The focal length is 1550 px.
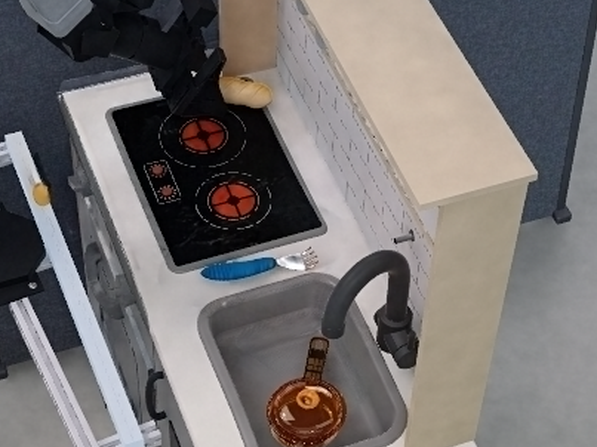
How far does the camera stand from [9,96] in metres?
2.134

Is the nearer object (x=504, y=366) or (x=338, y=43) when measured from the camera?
(x=338, y=43)

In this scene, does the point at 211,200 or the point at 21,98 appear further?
the point at 21,98

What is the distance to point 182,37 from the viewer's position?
1854 millimetres

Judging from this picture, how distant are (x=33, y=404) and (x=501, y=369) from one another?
76.0 centimetres

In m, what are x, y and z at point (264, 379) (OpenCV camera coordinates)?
(-0.039, 0.178, 1.765)

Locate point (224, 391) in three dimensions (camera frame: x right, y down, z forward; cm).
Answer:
(-8.0, 18.1, 167.3)

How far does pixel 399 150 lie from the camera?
132.3 centimetres

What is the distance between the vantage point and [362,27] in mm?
1423

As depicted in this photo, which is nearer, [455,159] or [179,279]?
[455,159]

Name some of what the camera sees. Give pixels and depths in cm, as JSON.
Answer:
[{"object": "amber clear lid", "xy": [294, 409], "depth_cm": 169.1}, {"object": "breadstick", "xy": [252, 99], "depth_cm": 194.1}, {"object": "amber clear pot", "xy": [320, 355], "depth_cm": 175.6}, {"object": "blue handled fork", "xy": [233, 267], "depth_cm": 177.2}]

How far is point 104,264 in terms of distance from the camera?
1984mm

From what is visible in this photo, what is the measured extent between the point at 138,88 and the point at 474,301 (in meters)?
0.693

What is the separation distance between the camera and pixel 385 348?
5.602 ft

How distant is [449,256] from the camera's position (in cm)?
137.5

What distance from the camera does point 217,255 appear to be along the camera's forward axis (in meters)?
1.795

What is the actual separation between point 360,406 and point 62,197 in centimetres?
73.7

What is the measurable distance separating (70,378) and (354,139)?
923 mm
